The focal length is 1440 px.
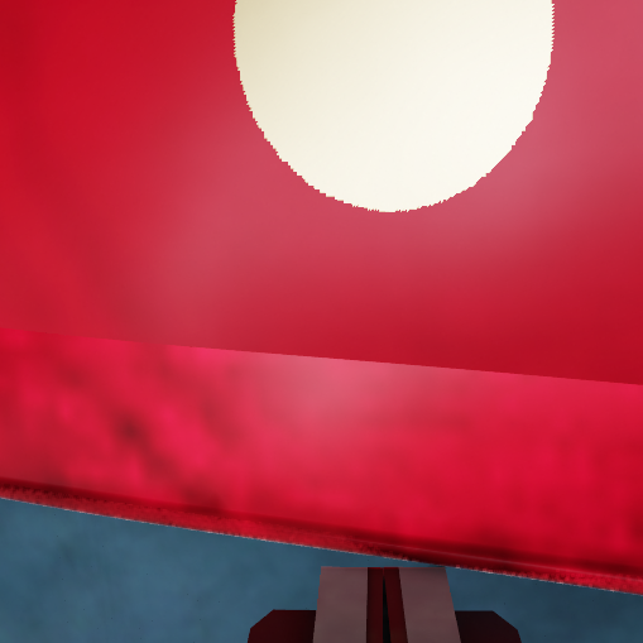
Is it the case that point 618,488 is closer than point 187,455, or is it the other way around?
point 618,488

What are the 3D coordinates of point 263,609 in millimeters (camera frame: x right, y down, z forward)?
(-10, 47, 235)

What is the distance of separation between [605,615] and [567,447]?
0.08 metres

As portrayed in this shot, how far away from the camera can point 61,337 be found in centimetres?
17.1

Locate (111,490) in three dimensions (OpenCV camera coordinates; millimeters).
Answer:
(-25, 20, 171)

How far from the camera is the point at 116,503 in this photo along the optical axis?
0.561ft

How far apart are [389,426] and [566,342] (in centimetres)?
2.2

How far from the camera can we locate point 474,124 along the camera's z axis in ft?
0.47

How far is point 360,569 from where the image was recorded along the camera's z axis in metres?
0.15

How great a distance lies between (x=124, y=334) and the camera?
6.56 inches

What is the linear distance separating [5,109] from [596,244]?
0.07m

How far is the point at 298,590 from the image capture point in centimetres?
23.3

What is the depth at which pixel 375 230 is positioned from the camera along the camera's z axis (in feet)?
0.49

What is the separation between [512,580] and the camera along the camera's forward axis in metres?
0.22

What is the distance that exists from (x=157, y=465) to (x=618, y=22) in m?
0.07

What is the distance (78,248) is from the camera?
0.550ft

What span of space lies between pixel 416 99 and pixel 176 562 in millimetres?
116

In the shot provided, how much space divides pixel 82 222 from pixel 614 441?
0.216ft

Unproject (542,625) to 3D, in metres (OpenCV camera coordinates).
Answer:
(0.034, 0.047, 0.222)
